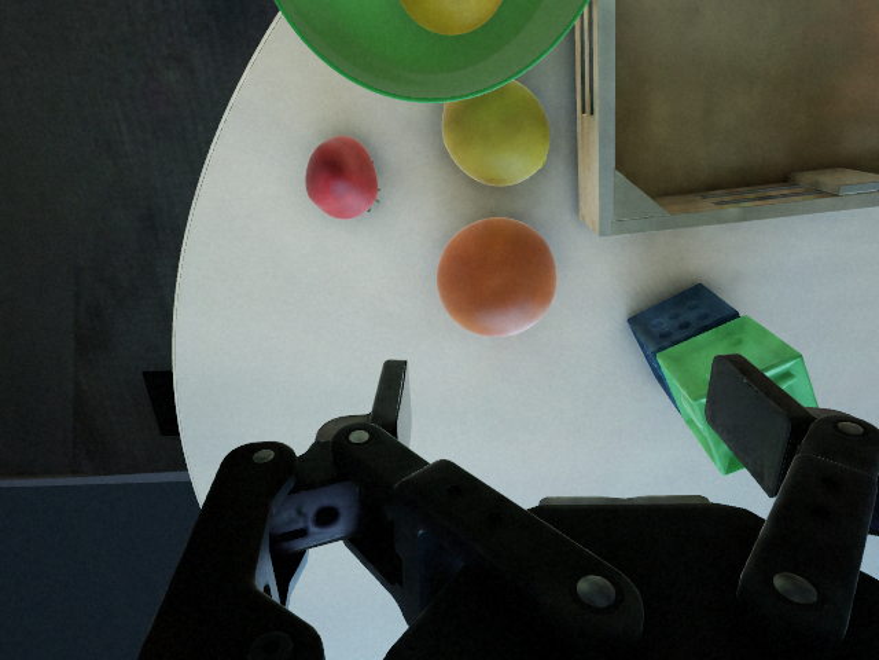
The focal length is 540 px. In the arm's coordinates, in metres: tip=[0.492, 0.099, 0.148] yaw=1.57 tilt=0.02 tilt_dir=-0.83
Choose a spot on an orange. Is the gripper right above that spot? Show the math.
Orange: pixel (504, 267)
Spot straight below the gripper: (512, 256)
Offset right in the picture ≈ -0.004 m
Offset up in the picture ≈ -0.005 m
Picture right, in the arm's axes = (cos(yaw), sin(yaw)) = (cos(1.57), sin(1.57)) = (0.001, 1.000)
Picture up, in the arm's axes = (-sin(yaw), cos(yaw)) = (-1.000, 0.001)
Move = offset right · picture right + offset up · picture up = -0.004 · (0.001, 1.000) + (-0.005) · (-1.000, 0.001) = (0.005, -0.004) m
Target = tip + move = (0.492, 0.099) + (0.005, -0.004) = (0.497, 0.095) m
Length of the move = √(0.005² + (-0.004)²) = 0.006 m
Lined up (within 0.02 m)? 0.006 < 0.02, so yes
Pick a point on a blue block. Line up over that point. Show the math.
Blue block: pixel (706, 310)
Spot straight below the gripper: (512, 256)
Offset right in the picture ≈ 0.124 m
Offset up in the picture ≈ -0.047 m
Picture right, in the arm's axes = (cos(yaw), sin(yaw)) = (cos(1.57), sin(1.57)) = (0.001, 1.000)
Picture up, in the arm's axes = (-sin(yaw), cos(yaw)) = (-1.000, 0.001)
Move = offset right · picture right + offset up · picture up = 0.124 · (0.001, 1.000) + (-0.047) · (-1.000, 0.001) = (0.047, 0.124) m
Target = tip + move = (0.492, 0.099) + (0.047, 0.124) = (0.539, 0.223) m
Length of the move = √(0.047² + 0.124²) = 0.133 m
Already lined up (within 0.02 m)? 0.133 ≥ 0.02, so no
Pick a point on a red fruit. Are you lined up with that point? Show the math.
Red fruit: pixel (350, 167)
Spot straight below the gripper: (512, 256)
Offset right in the picture ≈ -0.086 m
Offset up in the picture ≈ 0.047 m
Picture right, in the arm's axes = (cos(yaw), sin(yaw)) = (cos(1.57), sin(1.57)) = (0.001, 1.000)
Picture up, in the arm's axes = (-sin(yaw), cos(yaw)) = (-1.000, 0.001)
Move = offset right · picture right + offset up · picture up = -0.086 · (0.001, 1.000) + 0.047 · (-1.000, 0.001) = (-0.047, -0.086) m
Target = tip + move = (0.492, 0.099) + (-0.047, -0.086) = (0.445, 0.013) m
Length of the move = √((-0.047)² + (-0.086)²) = 0.098 m
Lined up (within 0.02 m)? 0.098 ≥ 0.02, so no
